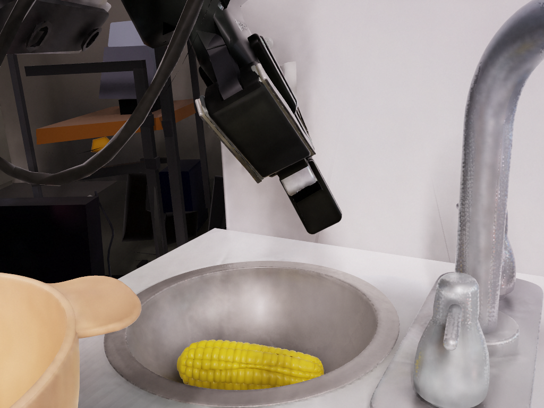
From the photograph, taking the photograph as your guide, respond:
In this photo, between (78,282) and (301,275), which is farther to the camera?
(301,275)

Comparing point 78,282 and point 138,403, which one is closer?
point 78,282

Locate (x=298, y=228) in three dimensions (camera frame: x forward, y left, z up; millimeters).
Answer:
(425, -21, -19)

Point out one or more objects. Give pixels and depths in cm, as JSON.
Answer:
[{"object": "tap knob", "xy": [466, 372], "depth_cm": 19.1}, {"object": "tap spout", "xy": [511, 45], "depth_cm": 18.9}]

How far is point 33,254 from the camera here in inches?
80.28

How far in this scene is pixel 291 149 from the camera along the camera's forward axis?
251 millimetres

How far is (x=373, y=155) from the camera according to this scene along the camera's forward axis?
1.243 ft

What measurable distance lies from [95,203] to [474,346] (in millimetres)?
1989

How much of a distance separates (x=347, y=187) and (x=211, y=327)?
140mm

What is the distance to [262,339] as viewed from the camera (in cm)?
36.6

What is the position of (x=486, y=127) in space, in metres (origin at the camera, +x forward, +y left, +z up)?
(0.213, -0.086, 0.031)

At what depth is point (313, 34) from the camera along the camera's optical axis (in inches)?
14.82

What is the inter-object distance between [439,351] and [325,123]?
0.227 metres

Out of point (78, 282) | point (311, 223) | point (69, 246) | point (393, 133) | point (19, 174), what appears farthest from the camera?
point (69, 246)

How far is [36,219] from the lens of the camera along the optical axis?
78.48 inches

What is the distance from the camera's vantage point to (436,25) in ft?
1.104

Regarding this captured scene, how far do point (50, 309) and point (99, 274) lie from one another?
2.052 metres

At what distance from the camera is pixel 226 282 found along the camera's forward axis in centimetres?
37.5
